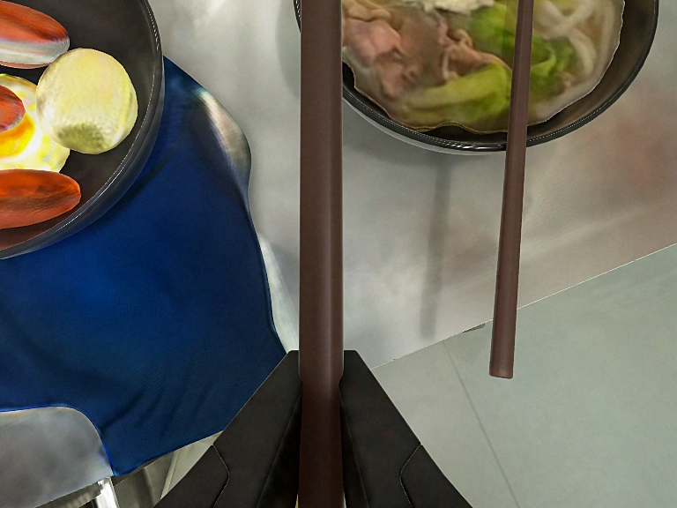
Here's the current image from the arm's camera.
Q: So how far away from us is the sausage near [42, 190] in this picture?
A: 26.8 cm.
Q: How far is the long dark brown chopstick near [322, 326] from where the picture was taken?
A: 9.3 cm.
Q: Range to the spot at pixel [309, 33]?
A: 9.4 cm.
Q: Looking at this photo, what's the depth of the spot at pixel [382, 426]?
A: 7.9 cm.
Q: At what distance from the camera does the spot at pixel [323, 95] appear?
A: 9.4 cm.
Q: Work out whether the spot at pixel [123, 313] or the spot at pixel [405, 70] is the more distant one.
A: The spot at pixel [123, 313].
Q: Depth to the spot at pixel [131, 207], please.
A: 30.4 cm.
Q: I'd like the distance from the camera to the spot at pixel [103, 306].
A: 29.3 cm.
